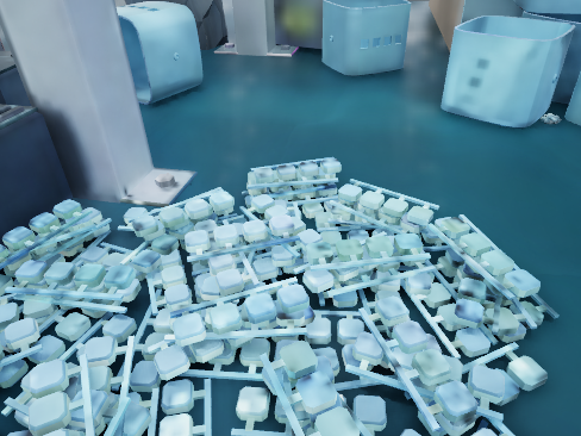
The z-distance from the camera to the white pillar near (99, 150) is 244 millimetres.
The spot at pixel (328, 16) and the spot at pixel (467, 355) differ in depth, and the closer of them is the spot at pixel (467, 355).
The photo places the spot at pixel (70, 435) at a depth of 125 millimetres.
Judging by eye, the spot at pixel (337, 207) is 237 millimetres from the camera.
